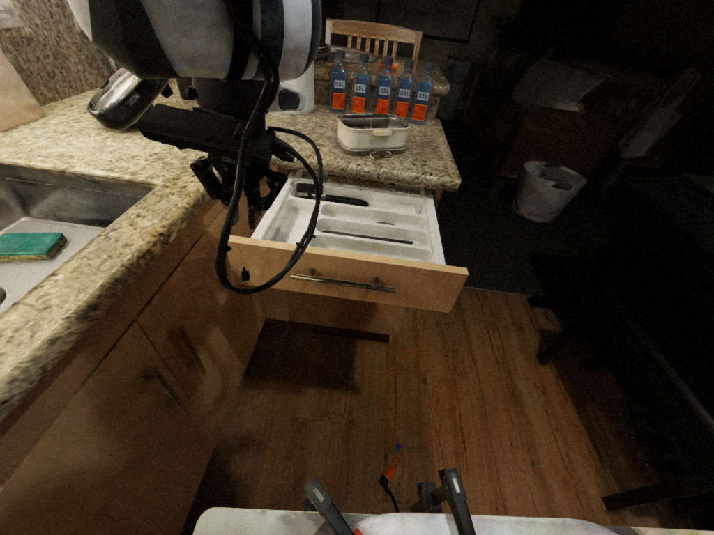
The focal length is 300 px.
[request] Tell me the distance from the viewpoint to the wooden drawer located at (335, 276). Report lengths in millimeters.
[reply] 592
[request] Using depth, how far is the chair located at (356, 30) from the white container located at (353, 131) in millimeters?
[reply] 1050
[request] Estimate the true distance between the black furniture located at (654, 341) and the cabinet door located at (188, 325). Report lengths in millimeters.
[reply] 1310
